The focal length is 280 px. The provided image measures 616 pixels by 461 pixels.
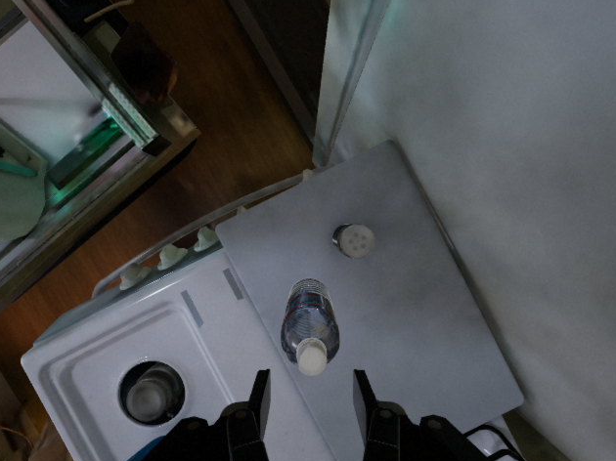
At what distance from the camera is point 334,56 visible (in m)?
0.43

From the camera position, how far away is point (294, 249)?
40.1 cm

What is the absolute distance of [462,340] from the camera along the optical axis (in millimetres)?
408

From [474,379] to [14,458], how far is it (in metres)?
1.86

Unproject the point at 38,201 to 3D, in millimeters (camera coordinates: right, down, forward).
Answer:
(-419, -45, 430)

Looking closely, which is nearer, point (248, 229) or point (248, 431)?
point (248, 431)

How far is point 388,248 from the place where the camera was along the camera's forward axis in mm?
403

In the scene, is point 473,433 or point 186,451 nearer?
point 186,451

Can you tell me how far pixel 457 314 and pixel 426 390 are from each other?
0.396 feet

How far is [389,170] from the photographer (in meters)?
0.40

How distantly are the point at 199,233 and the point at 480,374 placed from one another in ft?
1.56

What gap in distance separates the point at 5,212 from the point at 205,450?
1.633 feet

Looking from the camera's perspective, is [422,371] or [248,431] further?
[422,371]

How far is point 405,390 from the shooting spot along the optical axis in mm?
408

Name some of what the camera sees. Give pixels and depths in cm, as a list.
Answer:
- oven door handle (242, 201): 55.3 cm
- clear plastic water bottle (302, 324): 23.6 cm
- stove knob (172, 254): 46.0 cm

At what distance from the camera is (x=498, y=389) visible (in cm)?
41.0

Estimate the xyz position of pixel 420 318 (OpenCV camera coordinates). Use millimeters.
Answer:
(165, 129, 406)

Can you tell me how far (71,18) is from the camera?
18.03 inches
